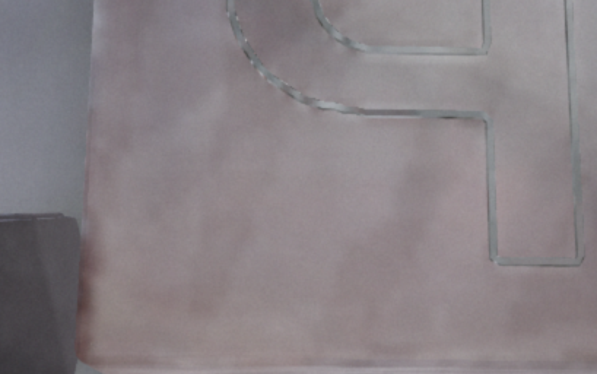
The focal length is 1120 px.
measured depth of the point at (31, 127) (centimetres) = 14.0
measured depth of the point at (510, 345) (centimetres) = 8.9
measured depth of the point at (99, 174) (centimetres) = 9.2
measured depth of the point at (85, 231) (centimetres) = 9.2
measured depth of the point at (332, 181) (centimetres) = 9.3
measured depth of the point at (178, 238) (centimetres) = 9.1
